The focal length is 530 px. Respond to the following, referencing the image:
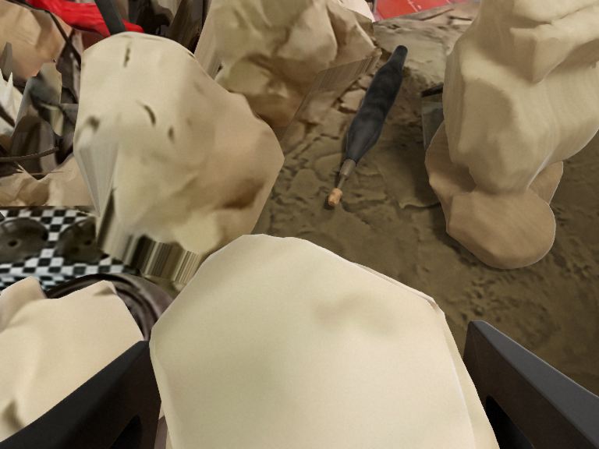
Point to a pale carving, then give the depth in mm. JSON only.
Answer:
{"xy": [161, 110], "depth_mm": 266}

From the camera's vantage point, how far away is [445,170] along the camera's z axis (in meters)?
0.33

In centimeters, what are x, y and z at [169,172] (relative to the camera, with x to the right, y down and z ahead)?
(-7.0, -2.8, 28.7)

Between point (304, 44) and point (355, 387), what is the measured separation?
1.128 feet

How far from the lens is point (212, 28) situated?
0.35m

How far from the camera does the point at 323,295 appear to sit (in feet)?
0.25

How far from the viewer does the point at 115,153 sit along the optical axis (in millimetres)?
280

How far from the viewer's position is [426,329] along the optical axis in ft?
0.26

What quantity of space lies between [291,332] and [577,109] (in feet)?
0.79

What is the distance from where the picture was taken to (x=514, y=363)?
85 millimetres

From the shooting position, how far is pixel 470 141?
28.0 cm

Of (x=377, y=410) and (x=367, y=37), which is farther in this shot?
(x=367, y=37)

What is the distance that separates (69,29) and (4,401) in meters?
0.57

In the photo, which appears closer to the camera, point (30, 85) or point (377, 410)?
point (377, 410)

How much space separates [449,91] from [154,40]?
15.9 centimetres

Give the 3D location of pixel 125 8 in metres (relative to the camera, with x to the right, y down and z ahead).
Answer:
(-0.258, -0.322, 0.791)

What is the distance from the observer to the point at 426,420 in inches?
2.73

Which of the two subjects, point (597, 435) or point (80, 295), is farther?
point (80, 295)
